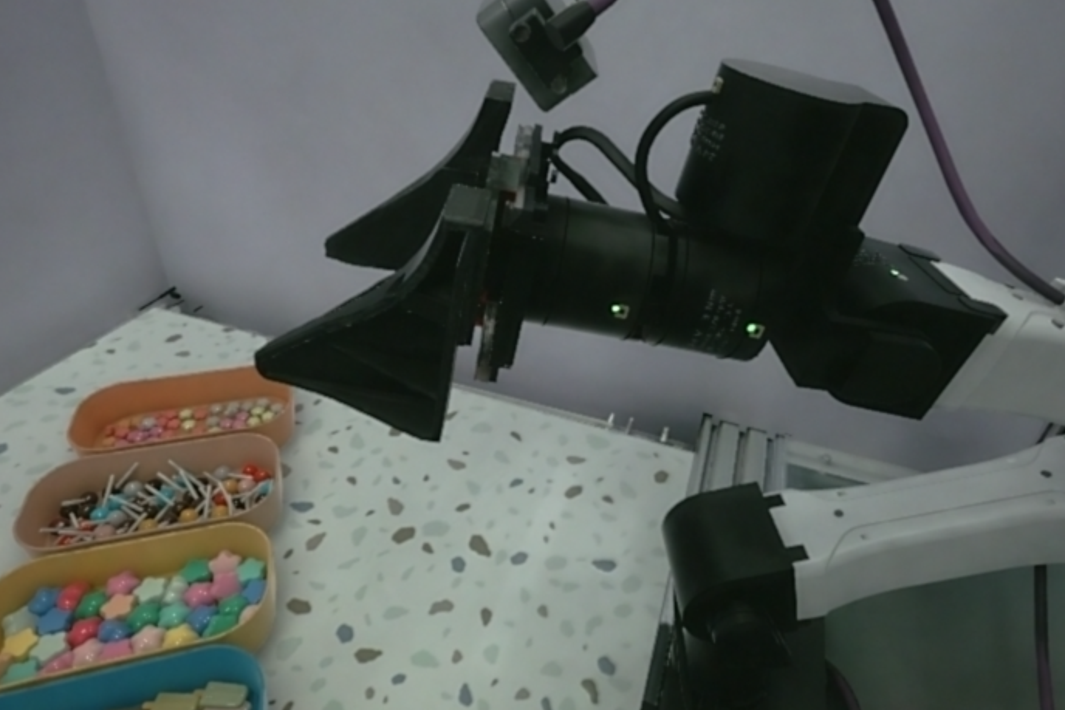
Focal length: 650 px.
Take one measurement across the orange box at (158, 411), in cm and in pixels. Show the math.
True span ≈ 19.8 cm
Endpoints: (72, 415), (293, 406)
Span in the image = √((293 − 72)² + (415 − 406)²) = 221 px
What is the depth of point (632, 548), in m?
0.573
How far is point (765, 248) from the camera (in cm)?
27.8
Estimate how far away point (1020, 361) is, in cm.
29.4
